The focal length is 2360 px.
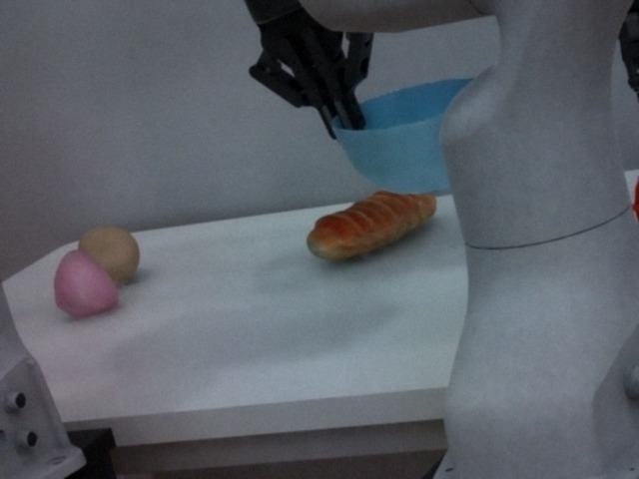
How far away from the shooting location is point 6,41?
99.62 inches

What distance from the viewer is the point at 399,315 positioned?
194.5 centimetres

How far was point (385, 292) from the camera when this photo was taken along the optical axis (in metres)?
2.028

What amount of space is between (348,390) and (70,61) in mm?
837

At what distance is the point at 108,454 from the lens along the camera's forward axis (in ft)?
5.945

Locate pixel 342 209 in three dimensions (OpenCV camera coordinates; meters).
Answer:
(0.024, -0.031, 2.390)

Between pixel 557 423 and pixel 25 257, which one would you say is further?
pixel 25 257

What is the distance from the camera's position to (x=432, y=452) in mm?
2463

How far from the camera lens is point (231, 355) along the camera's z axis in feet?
6.418

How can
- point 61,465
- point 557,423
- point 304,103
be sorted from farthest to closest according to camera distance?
1. point 304,103
2. point 61,465
3. point 557,423

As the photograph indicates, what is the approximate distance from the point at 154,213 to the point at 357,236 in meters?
0.426

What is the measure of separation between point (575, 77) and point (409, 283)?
61.7 centimetres

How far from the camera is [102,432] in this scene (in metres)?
1.785

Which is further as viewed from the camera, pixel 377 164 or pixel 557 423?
pixel 377 164

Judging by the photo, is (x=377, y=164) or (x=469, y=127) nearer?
(x=469, y=127)

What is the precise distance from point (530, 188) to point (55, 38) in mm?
1141

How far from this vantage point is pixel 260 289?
215.0cm

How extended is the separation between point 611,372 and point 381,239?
0.750m

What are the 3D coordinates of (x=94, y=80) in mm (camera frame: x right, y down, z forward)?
(-239, -169, 2498)

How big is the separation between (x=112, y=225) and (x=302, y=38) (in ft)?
1.803

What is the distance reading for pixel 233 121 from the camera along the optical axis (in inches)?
96.09

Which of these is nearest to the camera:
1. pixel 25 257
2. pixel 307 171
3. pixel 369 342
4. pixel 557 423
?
pixel 557 423

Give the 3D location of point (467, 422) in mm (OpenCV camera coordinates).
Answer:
(91, 112, 1443)
